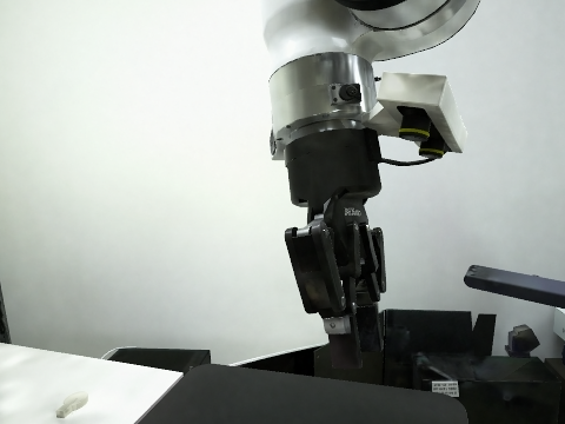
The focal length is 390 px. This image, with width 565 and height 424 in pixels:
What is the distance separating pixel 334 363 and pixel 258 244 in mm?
1466

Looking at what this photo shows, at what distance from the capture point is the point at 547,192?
1.509 meters

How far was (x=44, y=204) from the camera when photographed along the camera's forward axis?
1848 millimetres

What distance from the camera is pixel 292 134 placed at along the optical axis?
31.0cm

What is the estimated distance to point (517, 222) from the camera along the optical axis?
154.8 centimetres

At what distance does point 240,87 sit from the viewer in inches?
63.80

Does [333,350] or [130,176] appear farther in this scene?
[130,176]

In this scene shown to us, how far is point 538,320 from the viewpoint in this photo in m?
1.608

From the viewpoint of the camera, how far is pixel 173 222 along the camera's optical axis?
69.78 inches

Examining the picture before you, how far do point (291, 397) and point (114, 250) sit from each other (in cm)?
124.7

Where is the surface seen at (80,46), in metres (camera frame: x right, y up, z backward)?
(-0.846, 0.697, -1.689)

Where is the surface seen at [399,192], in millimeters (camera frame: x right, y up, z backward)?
(496, 82, -1598)

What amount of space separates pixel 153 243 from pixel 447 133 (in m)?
1.700

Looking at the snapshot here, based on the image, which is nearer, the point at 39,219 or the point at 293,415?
the point at 293,415

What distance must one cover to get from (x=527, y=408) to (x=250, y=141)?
151.2cm

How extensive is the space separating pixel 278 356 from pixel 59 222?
119.2cm

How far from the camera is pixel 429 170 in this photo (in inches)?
61.58

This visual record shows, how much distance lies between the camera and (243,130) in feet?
5.417

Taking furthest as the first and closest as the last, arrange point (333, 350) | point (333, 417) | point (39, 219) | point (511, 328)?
point (39, 219) → point (511, 328) → point (333, 417) → point (333, 350)

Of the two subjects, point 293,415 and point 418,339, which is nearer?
point 293,415

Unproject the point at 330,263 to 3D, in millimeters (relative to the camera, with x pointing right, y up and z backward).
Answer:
(31, -33, -246)

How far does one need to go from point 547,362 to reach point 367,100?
1793mm

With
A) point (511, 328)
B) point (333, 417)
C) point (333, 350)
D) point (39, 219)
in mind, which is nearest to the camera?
point (333, 350)
